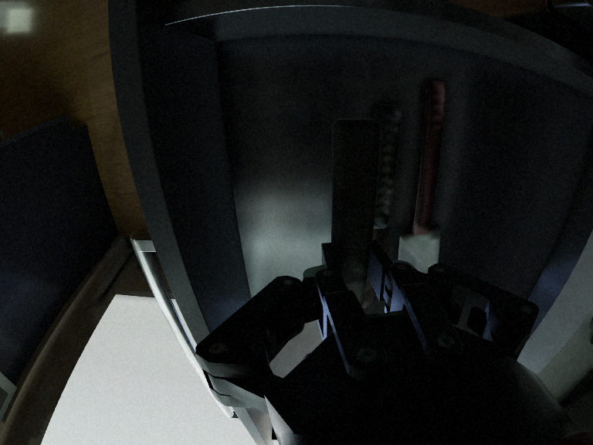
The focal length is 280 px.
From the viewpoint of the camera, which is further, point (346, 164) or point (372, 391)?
point (346, 164)

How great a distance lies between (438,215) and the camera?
0.940 feet

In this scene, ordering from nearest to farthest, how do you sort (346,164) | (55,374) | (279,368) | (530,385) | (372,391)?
1. (530,385)
2. (372,391)
3. (346,164)
4. (279,368)
5. (55,374)

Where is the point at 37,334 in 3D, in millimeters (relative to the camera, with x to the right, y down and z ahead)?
(-862, 374, 573)

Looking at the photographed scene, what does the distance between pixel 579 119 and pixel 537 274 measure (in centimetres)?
27.0

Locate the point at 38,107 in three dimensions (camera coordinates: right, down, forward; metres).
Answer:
(-1.213, -0.538, 0.807)

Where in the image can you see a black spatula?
[350,156]

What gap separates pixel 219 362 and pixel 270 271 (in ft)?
0.822

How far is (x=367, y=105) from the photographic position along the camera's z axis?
22.8 centimetres

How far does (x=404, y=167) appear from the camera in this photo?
0.258 m

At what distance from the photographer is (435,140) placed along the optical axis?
23.2cm

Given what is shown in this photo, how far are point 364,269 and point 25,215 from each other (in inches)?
39.71

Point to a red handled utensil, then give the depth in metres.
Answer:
(413,249), 0.293 metres

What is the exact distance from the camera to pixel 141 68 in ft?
0.315

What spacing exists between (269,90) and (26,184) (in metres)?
0.927

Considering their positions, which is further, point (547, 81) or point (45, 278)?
point (45, 278)

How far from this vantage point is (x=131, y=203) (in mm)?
1077

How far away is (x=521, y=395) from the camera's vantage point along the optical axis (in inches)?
1.18

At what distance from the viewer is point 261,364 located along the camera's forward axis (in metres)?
0.078
